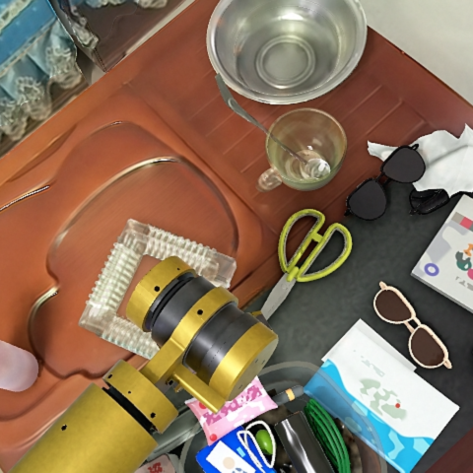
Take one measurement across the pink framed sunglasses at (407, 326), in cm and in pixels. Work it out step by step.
Real size ≈ 12.0 cm
Edges: (378, 291), (440, 365)
Apparent size = sqrt((440 - 378)^2 + (365 - 291)^2) = 97 px
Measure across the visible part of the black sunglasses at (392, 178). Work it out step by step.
Real size ≈ 11.9 cm
Edges: (355, 215), (418, 153)
Apparent size = sqrt((418 - 355)^2 + (215 - 153)^2) = 88 px
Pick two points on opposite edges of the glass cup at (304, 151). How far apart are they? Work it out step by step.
Real size ≈ 11.3 cm
Edges: (296, 189), (314, 108)
Apparent size = sqrt((314 - 296)^2 + (189 - 108)^2) = 83 px
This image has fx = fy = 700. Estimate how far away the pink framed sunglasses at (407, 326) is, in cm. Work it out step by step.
Depth = focal length * real size / apparent size = 700 * 12.0 / 97 = 86.6 cm
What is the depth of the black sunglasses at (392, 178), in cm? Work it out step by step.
Depth = focal length * real size / apparent size = 700 * 11.9 / 88 = 94.7 cm
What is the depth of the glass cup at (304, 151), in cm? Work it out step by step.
Depth = focal length * real size / apparent size = 700 * 11.3 / 83 = 95.3 cm
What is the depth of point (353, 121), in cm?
102.2
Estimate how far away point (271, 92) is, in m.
1.046
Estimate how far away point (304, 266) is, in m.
0.957
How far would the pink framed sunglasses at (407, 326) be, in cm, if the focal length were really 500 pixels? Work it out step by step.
Depth = focal length * real size / apparent size = 500 * 12.0 / 97 = 61.9 cm
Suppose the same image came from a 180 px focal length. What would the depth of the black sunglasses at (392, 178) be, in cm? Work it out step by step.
Depth = focal length * real size / apparent size = 180 * 11.9 / 88 = 24.3 cm
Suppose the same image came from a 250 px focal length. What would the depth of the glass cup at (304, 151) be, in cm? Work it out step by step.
Depth = focal length * real size / apparent size = 250 * 11.3 / 83 = 34.0 cm
